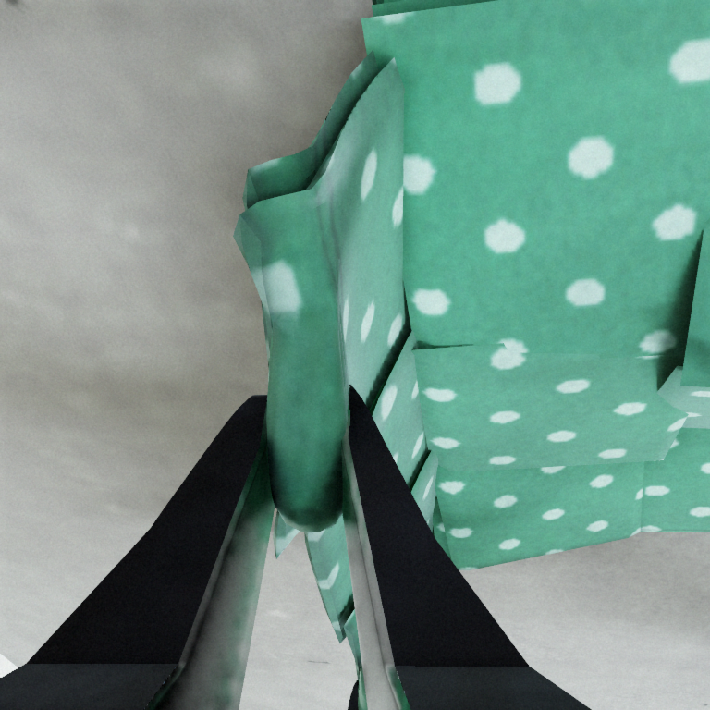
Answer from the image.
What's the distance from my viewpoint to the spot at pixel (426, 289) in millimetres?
about 191 mm
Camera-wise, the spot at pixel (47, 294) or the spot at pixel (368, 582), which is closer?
the spot at pixel (368, 582)
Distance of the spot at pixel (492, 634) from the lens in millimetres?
about 95 mm
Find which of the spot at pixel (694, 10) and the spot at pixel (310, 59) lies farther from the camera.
the spot at pixel (310, 59)
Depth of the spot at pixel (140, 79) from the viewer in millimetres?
about 219 mm
